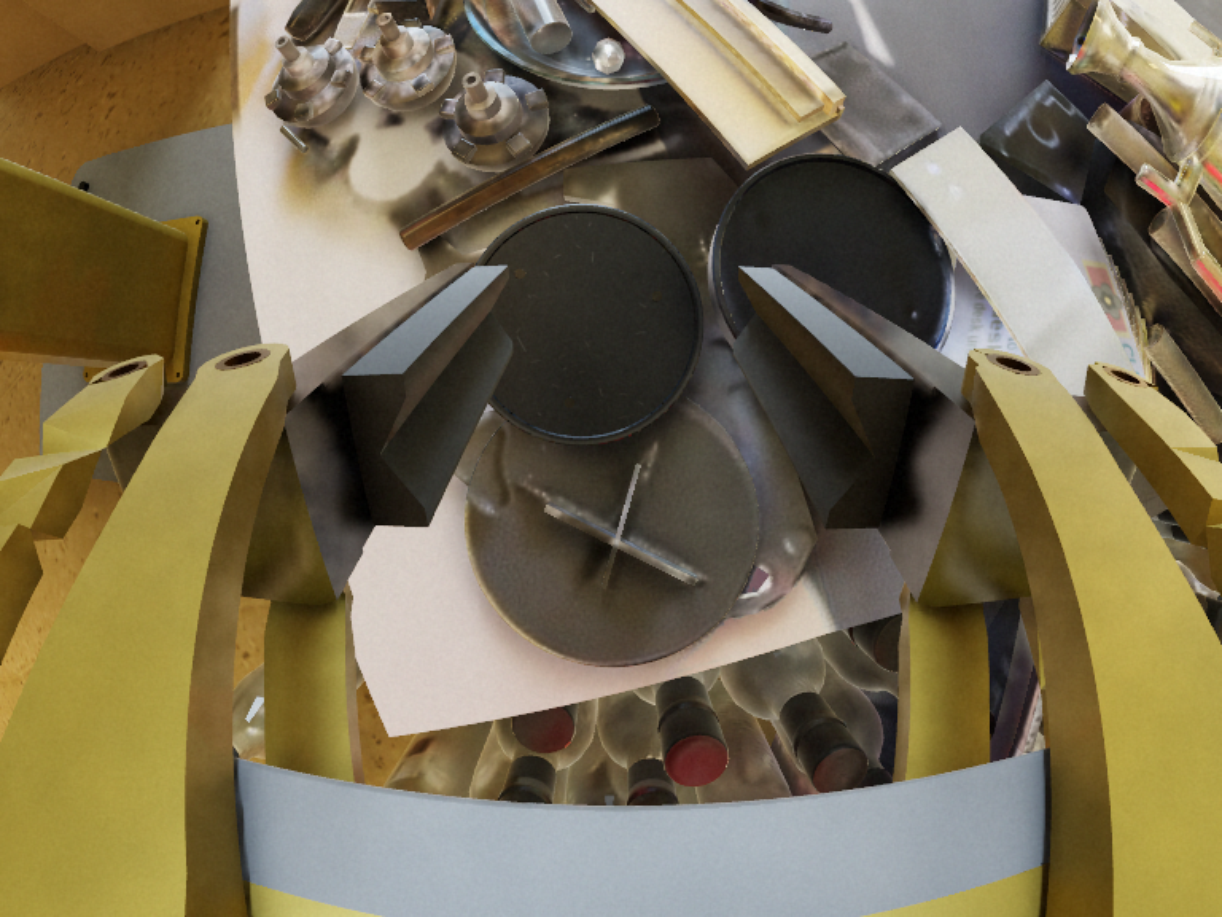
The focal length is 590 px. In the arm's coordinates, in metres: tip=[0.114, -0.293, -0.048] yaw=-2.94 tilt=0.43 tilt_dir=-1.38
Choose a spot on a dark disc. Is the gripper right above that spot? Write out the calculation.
Dark disc: at (621, 564)
Where the gripper would land: (620, 337)
Offset right in the image ~ 0.001 m
Offset up in the image ~ -0.072 m
Image right, in the arm's axes = (cos(yaw), sin(yaw)) = (cos(-2.94), sin(-2.94)) = (-0.980, -0.200)
Image up, in the arm's axes = (-sin(yaw), cos(yaw)) = (0.200, -0.980)
Move = offset right * image right + offset up * image up = 0.001 * (-0.980, -0.200) + (-0.072) * (0.200, -0.980) = (-0.015, 0.070) m
Goal = tip + move = (0.114, -0.293) + (-0.015, 0.070) = (0.099, -0.223) m
Length of the move = sqrt((-0.015)**2 + 0.070**2) = 0.072 m
Lined up (within 0.02 m)? 0.072 >= 0.02, so no
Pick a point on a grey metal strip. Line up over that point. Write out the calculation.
Grey metal strip: at (1035, 268)
Where the gripper would land: (620, 337)
Offset right in the image ~ 0.131 m
Offset up in the image ~ 0.027 m
Image right, in the arm's axes = (cos(yaw), sin(yaw)) = (cos(-2.94), sin(-2.94)) = (-0.980, -0.200)
Image up, in the arm's axes = (-sin(yaw), cos(yaw)) = (0.200, -0.980)
Move = offset right * image right + offset up * image up = 0.131 * (-0.980, -0.200) + 0.027 * (0.200, -0.980) = (-0.123, -0.053) m
Goal = tip + move = (0.114, -0.293) + (-0.123, -0.053) = (-0.009, -0.346) m
Length of the move = sqrt((-0.123)**2 + (-0.053)**2) = 0.134 m
Already lined up (within 0.02 m)? 0.134 >= 0.02, so no
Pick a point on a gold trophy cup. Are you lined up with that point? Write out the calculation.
Gold trophy cup: at (1095, 39)
Where the gripper would land: (620, 337)
Offset right in the image ~ 0.158 m
Offset up in the image ~ 0.110 m
Image right, in the arm's axes = (cos(yaw), sin(yaw)) = (cos(-2.94), sin(-2.94)) = (-0.980, -0.200)
Image up, in the arm's axes = (-sin(yaw), cos(yaw)) = (0.200, -0.980)
Move = offset right * image right + offset up * image up = 0.158 * (-0.980, -0.200) + 0.110 * (0.200, -0.980) = (-0.133, -0.139) m
Goal = tip + move = (0.114, -0.293) + (-0.133, -0.139) = (-0.019, -0.432) m
Length of the move = sqrt((-0.133)**2 + (-0.139)**2) = 0.192 m
Lined up (within 0.02 m)? 0.192 >= 0.02, so no
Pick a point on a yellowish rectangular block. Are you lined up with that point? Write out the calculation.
Yellowish rectangular block: at (751, 96)
Where the gripper would land: (620, 337)
Offset right in the image ~ 0.041 m
Offset up in the image ~ 0.081 m
Image right, in the arm's axes = (cos(yaw), sin(yaw)) = (cos(-2.94), sin(-2.94)) = (-0.980, -0.200)
Image up, in the arm's axes = (-sin(yaw), cos(yaw)) = (0.200, -0.980)
Move = offset right * image right + offset up * image up = 0.041 * (-0.980, -0.200) + 0.081 * (0.200, -0.980) = (-0.024, -0.088) m
Goal = tip + move = (0.114, -0.293) + (-0.024, -0.088) = (0.090, -0.381) m
Length of the move = sqrt((-0.024)**2 + (-0.088)**2) = 0.091 m
Lined up (within 0.02 m)? 0.091 >= 0.02, so no
